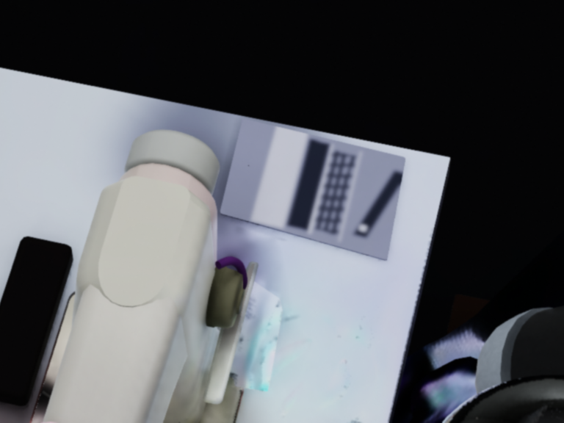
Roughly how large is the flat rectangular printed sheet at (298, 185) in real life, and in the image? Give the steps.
Real size ~ 16.6 cm
Endpoints: (229, 169), (396, 209)
Size in the image = sqrt((396 - 229)**2 + (209 - 169)**2) = 172 px
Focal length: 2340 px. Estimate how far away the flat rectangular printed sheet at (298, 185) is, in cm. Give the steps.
Distance = focal length * real size / size in the image = 2340 * 16.6 / 172 = 225.8 cm
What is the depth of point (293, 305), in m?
2.198
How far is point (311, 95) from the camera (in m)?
3.190
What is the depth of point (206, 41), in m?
3.239
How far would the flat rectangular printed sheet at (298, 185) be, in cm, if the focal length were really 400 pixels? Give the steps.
Distance = focal length * real size / size in the image = 400 * 16.6 / 172 = 38.6 cm
